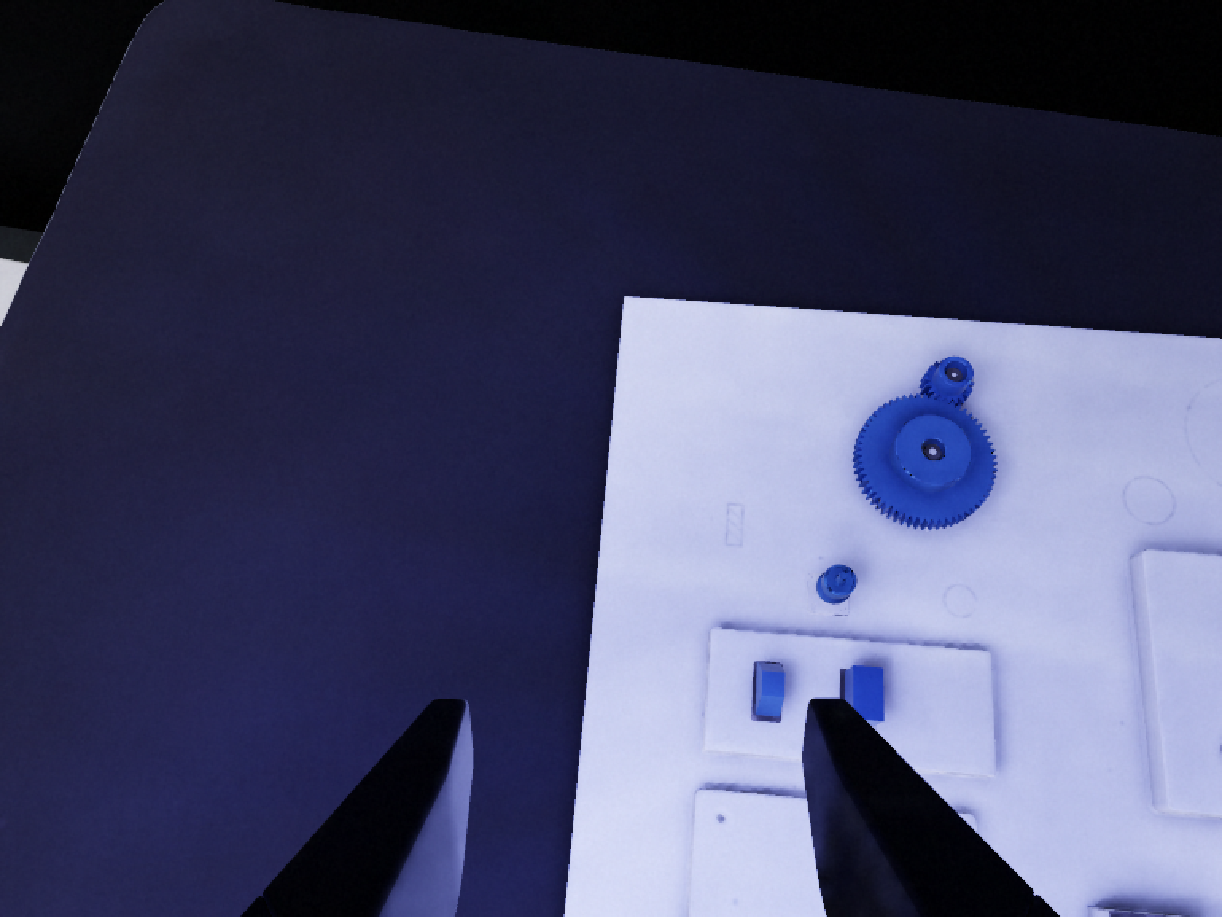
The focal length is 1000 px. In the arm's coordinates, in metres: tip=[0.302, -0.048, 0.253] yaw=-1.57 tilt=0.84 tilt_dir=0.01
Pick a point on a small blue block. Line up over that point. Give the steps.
Small blue block: pixel (775, 701)
Spot straight below the gripper: (631, 804)
Offset right in the image ≈ 0.058 m
Offset up in the image ≈ 0.038 m
Image right, in the arm's axes = (cos(yaw), sin(yaw)) = (cos(-1.57), sin(-1.57)) = (0.001, -1.000)
Image up, in the arm's axes = (-sin(yaw), cos(yaw)) = (1.000, 0.001)
Move = offset right × image right + offset up × image up = 0.058 × (0.001, -1.000) + 0.038 × (1.000, 0.001) = (0.038, -0.058) m
New position = tip + move = (0.302, -0.048) + (0.038, -0.058) = (0.340, -0.106) m
Length of the move = √(0.038² + (-0.058)²) = 0.069 m
Lined up to begin with (within 0.02 m)? 0.069 ≥ 0.02, so no
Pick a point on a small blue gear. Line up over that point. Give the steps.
Small blue gear: pixel (930, 384)
Spot straight below the gripper: (631, 804)
Offset right in the image ≈ 0.139 m
Offset up in the image ≈ 0.181 m
Image right, in the arm's axes = (cos(yaw), sin(yaw)) = (cos(-1.57), sin(-1.57)) = (0.001, -1.000)
Image up, in the arm's axes = (-sin(yaw), cos(yaw)) = (1.000, 0.001)
Move = offset right × image right + offset up × image up = 0.139 × (0.001, -1.000) + 0.181 × (1.000, 0.001) = (0.181, -0.139) m
New position = tip + move = (0.302, -0.048) + (0.181, -0.139) = (0.483, -0.187) m
Length of the move = √(0.181² + (-0.139)²) = 0.228 m
Lined up to begin with (within 0.02 m)? 0.228 ≥ 0.02, so no
